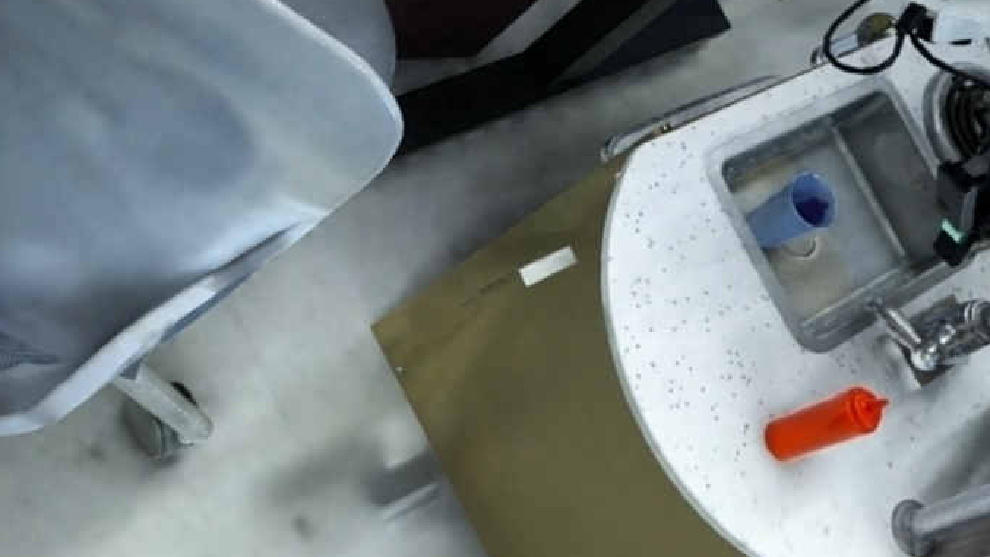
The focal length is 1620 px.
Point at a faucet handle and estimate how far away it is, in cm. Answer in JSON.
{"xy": [886, 316], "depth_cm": 128.9}
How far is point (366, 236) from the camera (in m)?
1.751
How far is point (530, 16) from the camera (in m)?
1.980
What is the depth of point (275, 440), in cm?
161.6
